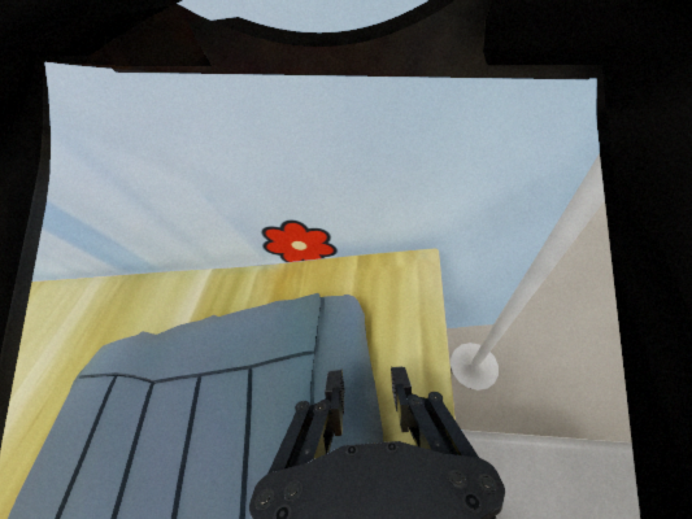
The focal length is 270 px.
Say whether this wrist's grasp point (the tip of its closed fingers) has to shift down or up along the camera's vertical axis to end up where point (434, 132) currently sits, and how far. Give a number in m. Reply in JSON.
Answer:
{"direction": "up", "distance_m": 0.153}

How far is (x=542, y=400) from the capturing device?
74.8 centimetres

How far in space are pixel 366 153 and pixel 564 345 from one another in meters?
0.965

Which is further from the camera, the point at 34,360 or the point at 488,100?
the point at 34,360

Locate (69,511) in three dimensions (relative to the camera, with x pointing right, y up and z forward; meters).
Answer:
(-0.182, -0.167, 0.186)

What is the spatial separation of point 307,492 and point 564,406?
3.097 feet

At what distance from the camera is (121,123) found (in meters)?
0.180

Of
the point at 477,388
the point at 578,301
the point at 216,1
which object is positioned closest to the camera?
the point at 216,1

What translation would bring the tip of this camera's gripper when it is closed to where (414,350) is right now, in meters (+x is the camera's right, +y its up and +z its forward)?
(0.040, 0.002, 0.038)

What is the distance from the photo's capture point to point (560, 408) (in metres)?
0.729

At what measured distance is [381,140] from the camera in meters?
0.176

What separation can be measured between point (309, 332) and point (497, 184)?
183mm

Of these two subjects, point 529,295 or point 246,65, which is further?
point 529,295

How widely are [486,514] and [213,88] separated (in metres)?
0.228

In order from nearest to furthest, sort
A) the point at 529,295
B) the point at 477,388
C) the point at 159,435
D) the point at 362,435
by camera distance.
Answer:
the point at 362,435, the point at 159,435, the point at 529,295, the point at 477,388

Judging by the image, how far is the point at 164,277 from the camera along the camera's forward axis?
31.8 cm

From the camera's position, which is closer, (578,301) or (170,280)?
(170,280)

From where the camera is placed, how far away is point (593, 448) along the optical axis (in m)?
0.487

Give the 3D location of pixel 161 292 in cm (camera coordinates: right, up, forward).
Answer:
(-20.2, -3.6, 30.6)

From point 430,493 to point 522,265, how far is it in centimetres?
26.4

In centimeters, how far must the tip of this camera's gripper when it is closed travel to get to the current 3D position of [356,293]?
8.8

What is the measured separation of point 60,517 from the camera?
0.188m

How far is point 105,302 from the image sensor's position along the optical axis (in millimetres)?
318

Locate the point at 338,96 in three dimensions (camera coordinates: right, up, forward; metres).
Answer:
(-0.004, 0.094, 0.155)

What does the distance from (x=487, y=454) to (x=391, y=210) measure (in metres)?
0.569

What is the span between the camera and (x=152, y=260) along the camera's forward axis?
0.313 metres

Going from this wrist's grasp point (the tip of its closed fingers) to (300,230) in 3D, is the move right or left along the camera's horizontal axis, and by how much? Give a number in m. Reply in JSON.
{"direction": "left", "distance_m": 0.056}
